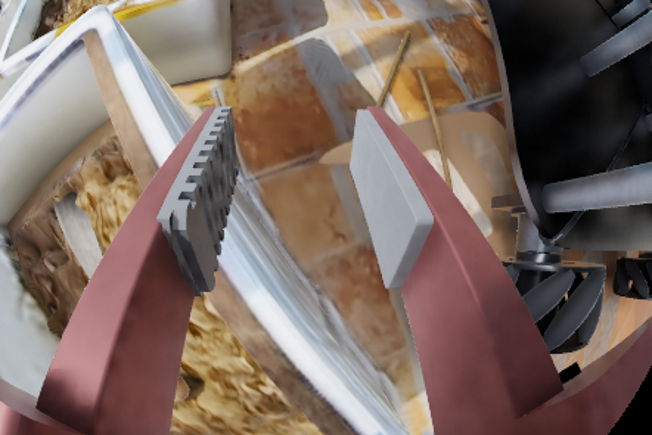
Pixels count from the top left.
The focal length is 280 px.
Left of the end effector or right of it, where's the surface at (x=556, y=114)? right
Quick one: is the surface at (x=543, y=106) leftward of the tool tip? no
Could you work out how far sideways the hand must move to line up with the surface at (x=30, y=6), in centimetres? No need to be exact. left 31 centimetres
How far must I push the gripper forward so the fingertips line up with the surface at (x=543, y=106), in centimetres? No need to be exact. approximately 8 centimetres
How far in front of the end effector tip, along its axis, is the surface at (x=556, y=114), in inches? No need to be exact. approximately 3 inches
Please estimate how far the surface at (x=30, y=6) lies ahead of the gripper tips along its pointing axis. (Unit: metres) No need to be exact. approximately 0.21 metres
